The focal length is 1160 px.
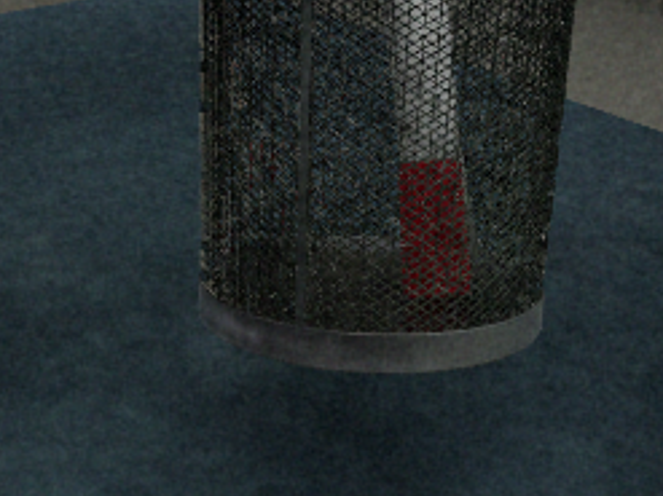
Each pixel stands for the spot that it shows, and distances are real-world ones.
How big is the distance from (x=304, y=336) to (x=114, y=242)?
0.665 ft

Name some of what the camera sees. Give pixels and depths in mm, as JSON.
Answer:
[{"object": "black pen cup", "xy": [299, 323], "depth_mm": 246}]

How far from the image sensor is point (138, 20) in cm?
68.1

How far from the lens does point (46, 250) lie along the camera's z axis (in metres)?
0.421

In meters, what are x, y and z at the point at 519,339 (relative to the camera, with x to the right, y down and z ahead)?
(0.042, 0.020, 0.259)

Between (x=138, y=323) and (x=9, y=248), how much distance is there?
6.8 centimetres

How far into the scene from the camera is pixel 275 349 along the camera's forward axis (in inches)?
9.83

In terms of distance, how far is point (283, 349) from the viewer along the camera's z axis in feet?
0.816

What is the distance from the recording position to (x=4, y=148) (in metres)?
0.496

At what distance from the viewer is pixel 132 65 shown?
0.610m

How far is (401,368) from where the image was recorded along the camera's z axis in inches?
9.61

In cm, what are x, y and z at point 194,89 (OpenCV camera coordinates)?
(-6.9, -8.0, 58.8)

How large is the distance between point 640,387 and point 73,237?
210 mm

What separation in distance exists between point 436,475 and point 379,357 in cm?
9.9

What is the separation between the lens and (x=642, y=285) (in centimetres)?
45.3
